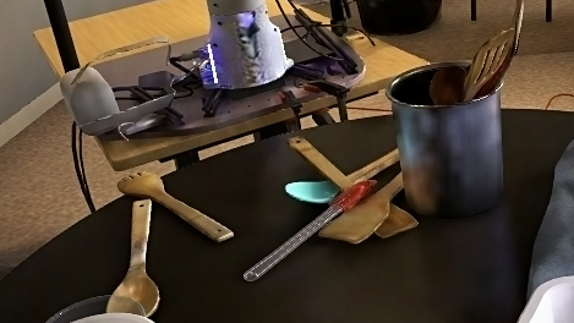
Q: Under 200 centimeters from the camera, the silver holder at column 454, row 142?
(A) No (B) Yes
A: B
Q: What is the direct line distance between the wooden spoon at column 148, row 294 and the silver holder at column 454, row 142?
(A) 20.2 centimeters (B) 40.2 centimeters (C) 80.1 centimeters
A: B
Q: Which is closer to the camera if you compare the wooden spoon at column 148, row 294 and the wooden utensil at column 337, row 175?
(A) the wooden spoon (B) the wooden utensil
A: A
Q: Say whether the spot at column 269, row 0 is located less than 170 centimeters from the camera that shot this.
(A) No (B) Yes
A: A
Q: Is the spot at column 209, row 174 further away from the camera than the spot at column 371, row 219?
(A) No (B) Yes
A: B
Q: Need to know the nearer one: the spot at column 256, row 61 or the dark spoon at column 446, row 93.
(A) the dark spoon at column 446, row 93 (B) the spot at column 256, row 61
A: A
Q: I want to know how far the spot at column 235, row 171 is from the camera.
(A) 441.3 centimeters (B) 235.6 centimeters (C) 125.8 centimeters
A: C
